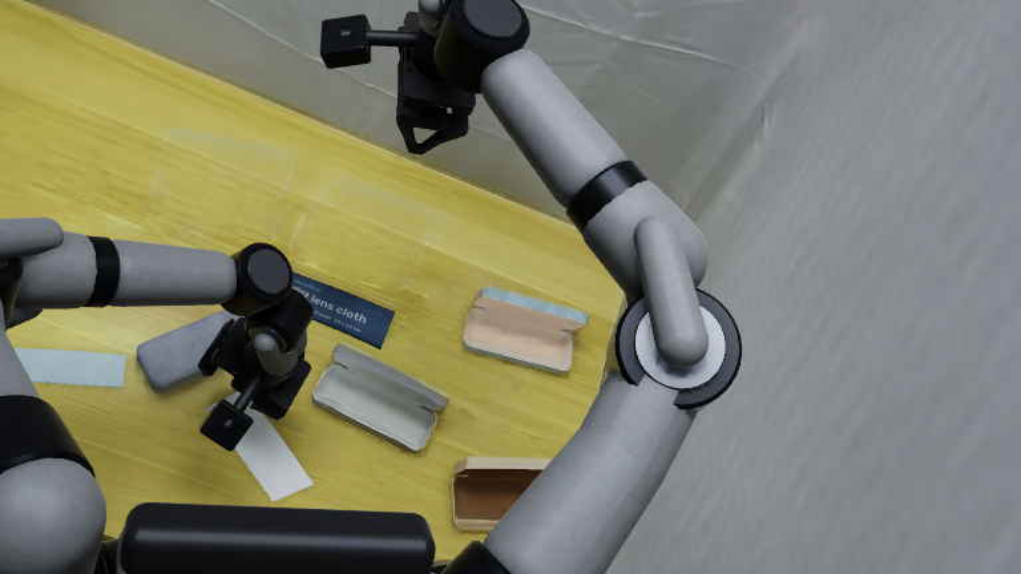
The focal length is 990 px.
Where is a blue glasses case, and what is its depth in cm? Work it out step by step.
Pixel: (505, 330)
Endpoints: (467, 314), (574, 343)
Apparent span = sqrt((574 - 467)^2 + (343 - 314)^2) = 111 px
Real span ≈ 15.8 cm
Distance from the camera = focal length * real span / apparent span = 990 * 15.8 / 111 = 140.9 cm
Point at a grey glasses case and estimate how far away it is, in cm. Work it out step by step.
Pixel: (364, 397)
Endpoints: (324, 371), (434, 426)
Apparent span = sqrt((434 - 324)^2 + (426 - 371)^2) = 123 px
Real span ≈ 16.1 cm
Distance from the camera = focal length * real span / apparent span = 990 * 16.1 / 123 = 129.6 cm
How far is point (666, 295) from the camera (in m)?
0.664
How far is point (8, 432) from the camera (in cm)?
60.6
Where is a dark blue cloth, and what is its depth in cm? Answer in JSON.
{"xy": [326, 296], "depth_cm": 134.5}
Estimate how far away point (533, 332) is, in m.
1.423
